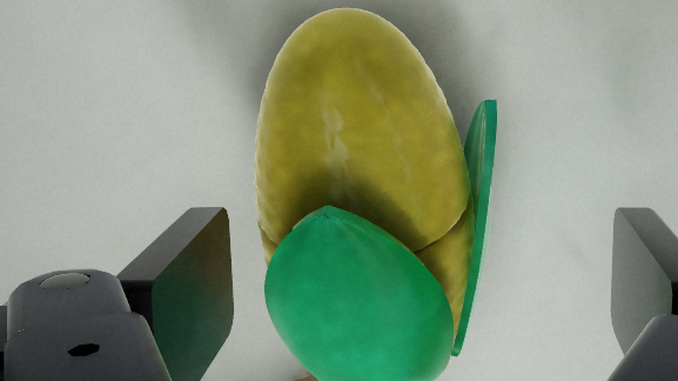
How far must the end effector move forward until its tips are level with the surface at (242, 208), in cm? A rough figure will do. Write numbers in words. Three centimetres
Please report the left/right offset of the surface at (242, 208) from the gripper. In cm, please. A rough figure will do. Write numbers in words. Four centimetres to the left
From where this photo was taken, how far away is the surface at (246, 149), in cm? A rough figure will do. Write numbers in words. Seventeen centimetres
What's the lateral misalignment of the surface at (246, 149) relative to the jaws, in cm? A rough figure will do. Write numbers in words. Four centimetres to the left
